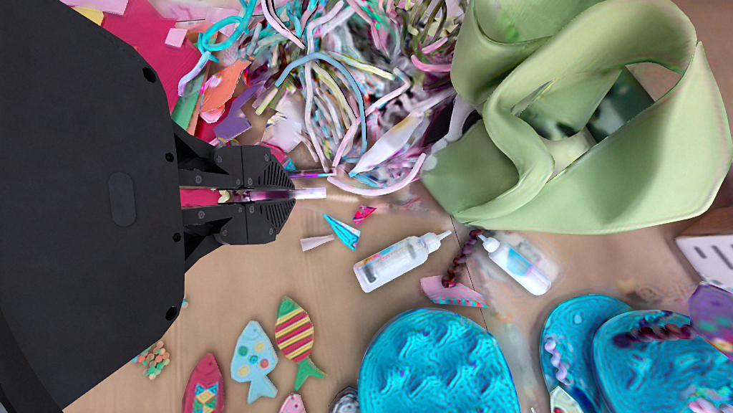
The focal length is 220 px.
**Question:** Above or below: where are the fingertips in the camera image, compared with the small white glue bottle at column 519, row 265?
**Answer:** above

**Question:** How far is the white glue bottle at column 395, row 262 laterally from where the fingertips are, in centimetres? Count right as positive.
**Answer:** 10.6

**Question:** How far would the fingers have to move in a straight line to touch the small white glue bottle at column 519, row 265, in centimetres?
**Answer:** 25.4

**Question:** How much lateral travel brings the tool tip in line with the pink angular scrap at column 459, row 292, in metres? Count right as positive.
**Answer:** 0.178

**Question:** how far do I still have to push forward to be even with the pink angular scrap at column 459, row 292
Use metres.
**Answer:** 0.046

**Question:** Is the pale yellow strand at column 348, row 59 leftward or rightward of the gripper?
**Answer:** right

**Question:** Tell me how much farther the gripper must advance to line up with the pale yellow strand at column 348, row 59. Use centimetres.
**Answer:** 6.7

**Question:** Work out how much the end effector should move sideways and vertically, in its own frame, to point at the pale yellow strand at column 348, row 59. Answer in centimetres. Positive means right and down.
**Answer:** (5.4, -15.3)

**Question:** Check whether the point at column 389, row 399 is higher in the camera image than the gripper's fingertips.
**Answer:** no

